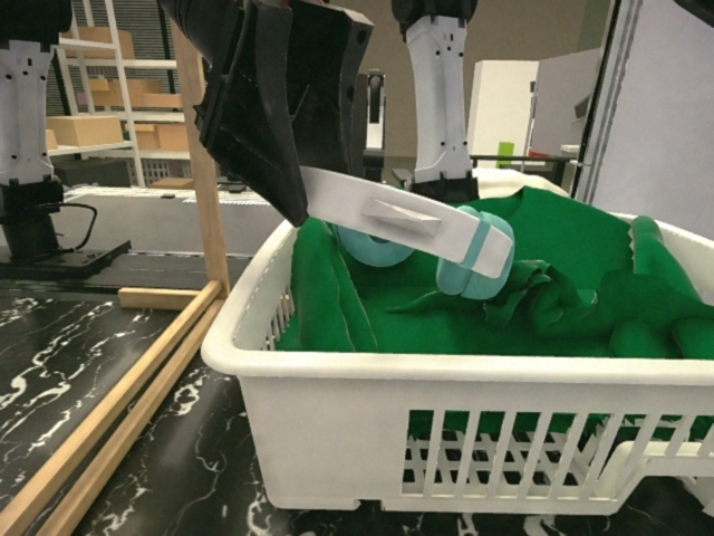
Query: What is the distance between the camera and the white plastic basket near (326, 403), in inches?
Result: 9.2 inches
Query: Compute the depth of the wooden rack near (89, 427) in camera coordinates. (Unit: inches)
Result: 11.9 inches
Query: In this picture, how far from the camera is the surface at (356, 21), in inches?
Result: 9.9 inches
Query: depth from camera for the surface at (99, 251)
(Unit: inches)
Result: 26.4 inches
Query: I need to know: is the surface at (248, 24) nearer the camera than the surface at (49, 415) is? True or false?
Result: true
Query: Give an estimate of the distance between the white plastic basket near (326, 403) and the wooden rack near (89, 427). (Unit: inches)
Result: 7.6 inches
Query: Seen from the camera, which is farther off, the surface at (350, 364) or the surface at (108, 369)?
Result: the surface at (108, 369)
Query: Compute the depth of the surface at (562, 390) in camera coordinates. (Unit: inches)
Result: 8.9 inches
